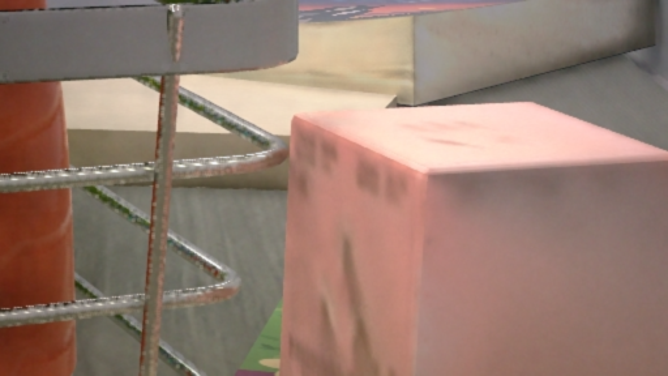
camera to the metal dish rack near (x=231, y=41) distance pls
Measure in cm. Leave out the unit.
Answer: 45.2
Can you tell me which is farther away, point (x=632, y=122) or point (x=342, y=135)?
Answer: point (x=632, y=122)
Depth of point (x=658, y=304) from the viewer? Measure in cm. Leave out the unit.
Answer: 45.9
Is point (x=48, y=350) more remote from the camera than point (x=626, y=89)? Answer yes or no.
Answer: No.
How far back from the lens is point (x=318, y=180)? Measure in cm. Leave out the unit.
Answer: 46.9
